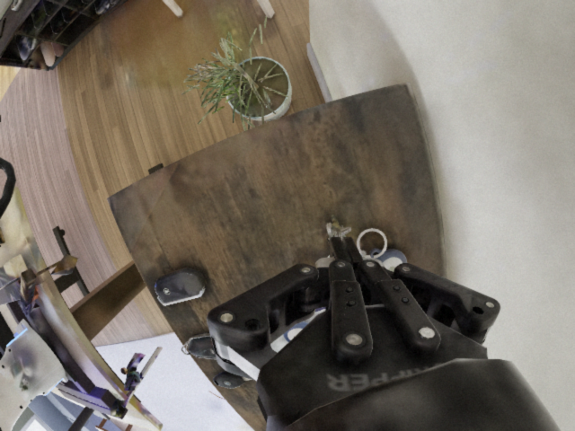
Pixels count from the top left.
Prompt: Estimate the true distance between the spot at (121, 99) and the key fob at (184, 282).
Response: Estimated: 1.166 metres.

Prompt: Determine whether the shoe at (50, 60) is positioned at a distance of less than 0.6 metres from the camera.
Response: no

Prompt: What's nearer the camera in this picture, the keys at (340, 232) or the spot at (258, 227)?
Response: Pretty sure it's the keys at (340, 232).

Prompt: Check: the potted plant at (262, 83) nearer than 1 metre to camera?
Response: yes

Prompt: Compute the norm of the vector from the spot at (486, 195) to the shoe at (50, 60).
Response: Looks like 1.934 metres.

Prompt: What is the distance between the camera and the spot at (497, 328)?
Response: The spot at (497, 328) sits about 0.152 metres away.

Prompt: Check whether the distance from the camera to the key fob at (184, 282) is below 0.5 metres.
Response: yes

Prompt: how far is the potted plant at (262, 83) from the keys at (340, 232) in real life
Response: The distance is about 0.675 metres.

